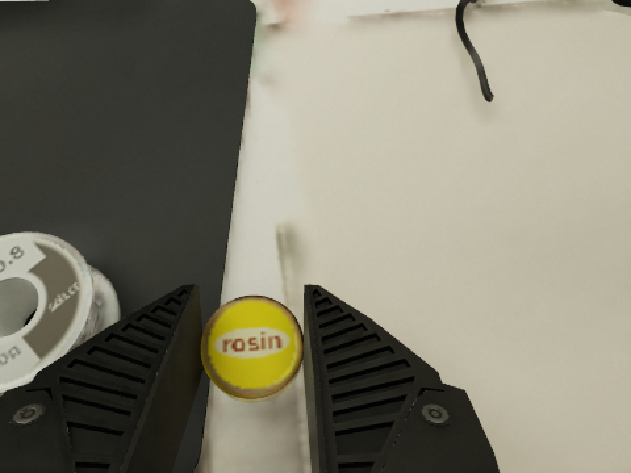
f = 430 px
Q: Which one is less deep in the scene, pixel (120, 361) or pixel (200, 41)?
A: pixel (120, 361)
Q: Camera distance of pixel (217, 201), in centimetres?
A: 19.8
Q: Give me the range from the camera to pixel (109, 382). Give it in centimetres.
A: 8.3
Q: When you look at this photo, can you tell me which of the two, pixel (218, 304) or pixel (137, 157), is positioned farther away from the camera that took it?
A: pixel (137, 157)
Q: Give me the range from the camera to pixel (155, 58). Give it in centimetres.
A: 23.6
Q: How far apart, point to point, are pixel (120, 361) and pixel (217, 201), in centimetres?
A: 11.6
